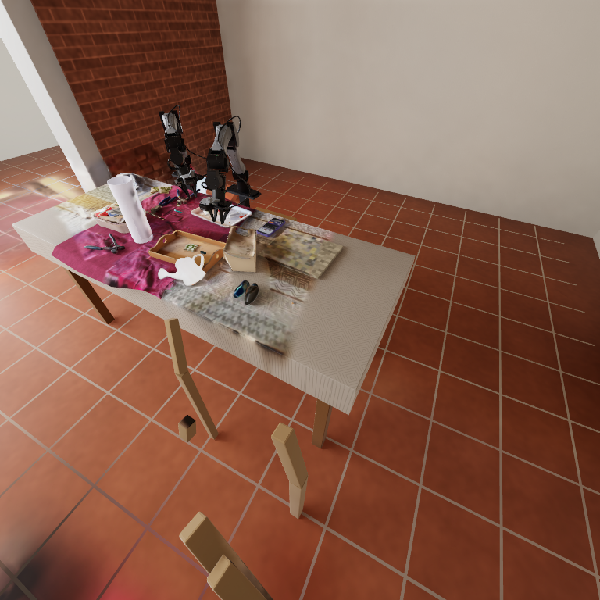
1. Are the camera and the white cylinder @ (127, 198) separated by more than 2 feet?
yes
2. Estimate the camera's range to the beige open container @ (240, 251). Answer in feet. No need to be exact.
4 feet
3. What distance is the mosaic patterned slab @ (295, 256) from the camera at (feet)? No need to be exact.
4 feet
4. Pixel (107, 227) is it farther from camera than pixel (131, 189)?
yes
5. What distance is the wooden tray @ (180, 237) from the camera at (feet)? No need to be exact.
4 feet
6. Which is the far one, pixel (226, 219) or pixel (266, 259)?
pixel (226, 219)
